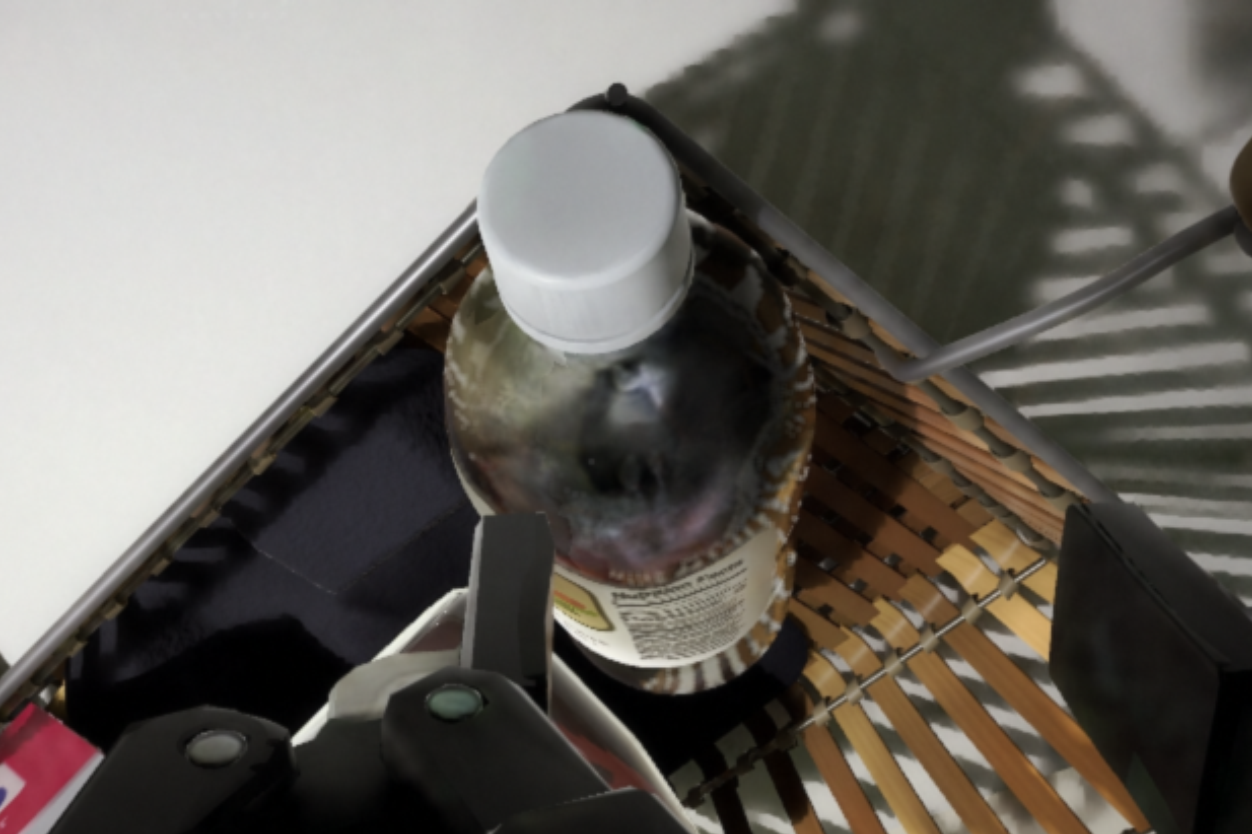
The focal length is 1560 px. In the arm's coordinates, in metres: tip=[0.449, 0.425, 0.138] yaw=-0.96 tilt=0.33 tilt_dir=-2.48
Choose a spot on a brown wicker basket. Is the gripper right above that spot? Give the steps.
Brown wicker basket: pixel (906, 402)
Where the gripper would land: (704, 162)
Offset right in the image ≈ 0.055 m
Offset up in the image ≈ -0.089 m
Image right, in the arm's axes = (cos(yaw), sin(yaw)) = (cos(-0.96), sin(-0.96)) = (0.574, -0.819)
Image up, in the arm's axes = (-sin(yaw), cos(yaw)) = (0.819, 0.574)
Move = offset right × image right + offset up × image up = 0.055 × (0.574, -0.819) + (-0.089) × (0.819, 0.574) = (-0.041, -0.096) m
Target = tip + move = (0.449, 0.425) + (-0.041, -0.096) = (0.408, 0.329) m
Length of the move = √((-0.041)² + (-0.096)²) = 0.104 m
Lined up (within 0.02 m)? 0.104 ≥ 0.02, so no
